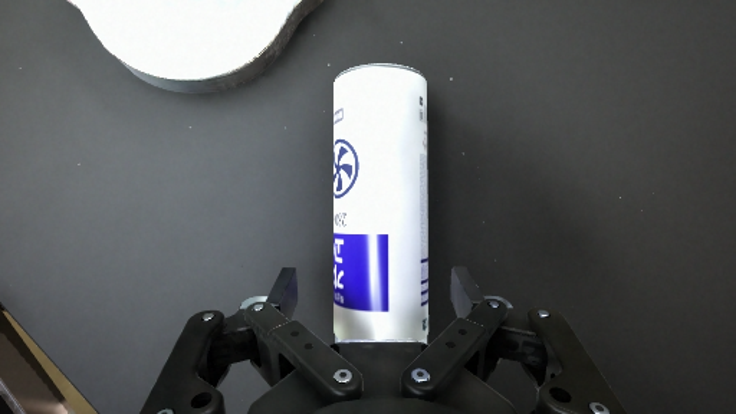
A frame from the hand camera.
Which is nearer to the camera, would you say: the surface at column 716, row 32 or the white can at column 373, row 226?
white can at column 373, row 226
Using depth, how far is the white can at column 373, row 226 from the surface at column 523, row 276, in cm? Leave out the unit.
13
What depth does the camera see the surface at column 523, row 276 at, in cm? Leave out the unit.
26
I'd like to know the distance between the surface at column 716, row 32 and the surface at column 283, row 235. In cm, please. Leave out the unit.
35
